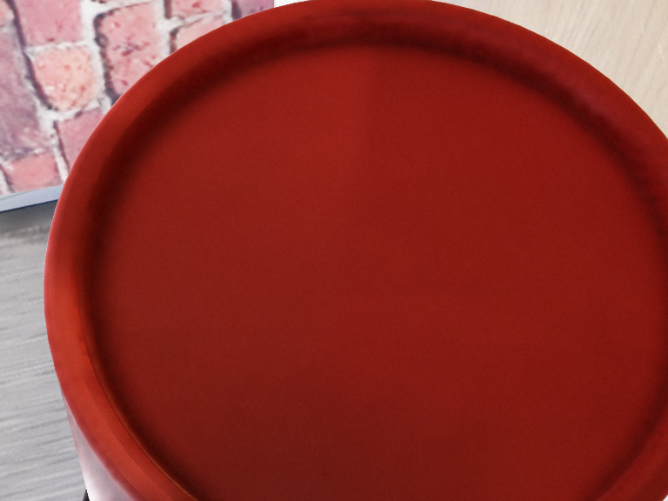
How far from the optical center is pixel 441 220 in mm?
81

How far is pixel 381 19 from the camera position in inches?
3.47

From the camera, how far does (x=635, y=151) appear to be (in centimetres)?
8.4

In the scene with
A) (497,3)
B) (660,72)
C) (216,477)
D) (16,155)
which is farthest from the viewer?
(16,155)

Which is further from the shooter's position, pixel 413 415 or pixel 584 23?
pixel 584 23

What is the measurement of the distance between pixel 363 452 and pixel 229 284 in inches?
0.64

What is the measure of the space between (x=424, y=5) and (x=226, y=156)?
0.071ft

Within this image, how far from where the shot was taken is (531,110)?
87 millimetres

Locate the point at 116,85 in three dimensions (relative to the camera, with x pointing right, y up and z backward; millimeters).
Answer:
(-229, 174, -1080)

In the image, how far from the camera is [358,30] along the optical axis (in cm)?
8.9

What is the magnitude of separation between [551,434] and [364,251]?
0.019m

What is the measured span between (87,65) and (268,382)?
1.013 meters

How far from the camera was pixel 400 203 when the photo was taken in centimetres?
8.2

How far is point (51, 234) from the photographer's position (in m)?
0.076

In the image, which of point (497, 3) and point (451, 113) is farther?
point (497, 3)

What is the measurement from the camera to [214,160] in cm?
8.3

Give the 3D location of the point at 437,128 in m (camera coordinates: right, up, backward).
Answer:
(0.009, 0.010, -0.086)

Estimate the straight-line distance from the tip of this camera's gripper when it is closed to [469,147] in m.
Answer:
0.034

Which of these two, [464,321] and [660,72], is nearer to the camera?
[464,321]

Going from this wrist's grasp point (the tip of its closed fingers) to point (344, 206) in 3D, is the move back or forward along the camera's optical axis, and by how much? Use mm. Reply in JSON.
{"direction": "back", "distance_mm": 30}

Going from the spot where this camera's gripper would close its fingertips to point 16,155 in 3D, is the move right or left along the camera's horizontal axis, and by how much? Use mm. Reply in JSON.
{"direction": "left", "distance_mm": 351}

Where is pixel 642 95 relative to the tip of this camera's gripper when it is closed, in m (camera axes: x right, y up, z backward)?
(0.135, 0.081, -0.357)

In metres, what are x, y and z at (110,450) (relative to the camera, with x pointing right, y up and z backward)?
(-0.015, -0.013, -0.068)

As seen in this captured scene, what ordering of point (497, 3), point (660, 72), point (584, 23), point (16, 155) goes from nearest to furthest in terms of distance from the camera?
point (660, 72)
point (584, 23)
point (497, 3)
point (16, 155)

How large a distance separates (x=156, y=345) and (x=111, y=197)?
1.3 centimetres

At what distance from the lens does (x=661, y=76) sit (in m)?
0.450
